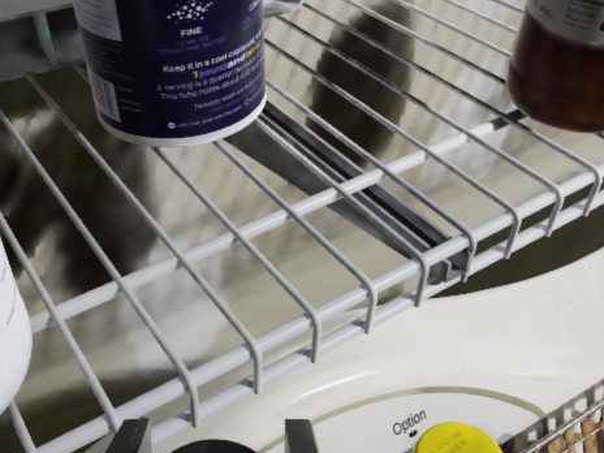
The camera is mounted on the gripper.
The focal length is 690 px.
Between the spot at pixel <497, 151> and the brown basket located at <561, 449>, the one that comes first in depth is the spot at pixel <497, 151>.
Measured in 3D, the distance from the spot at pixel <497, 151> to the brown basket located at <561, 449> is 237 mm.
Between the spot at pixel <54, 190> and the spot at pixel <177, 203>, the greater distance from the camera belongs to the spot at pixel <177, 203>.
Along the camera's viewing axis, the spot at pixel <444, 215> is 284 mm out.
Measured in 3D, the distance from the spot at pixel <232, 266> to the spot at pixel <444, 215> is 442 mm.
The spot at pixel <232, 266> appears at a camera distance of 705 mm.
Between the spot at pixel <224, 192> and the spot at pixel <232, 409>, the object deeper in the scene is the spot at pixel <224, 192>.
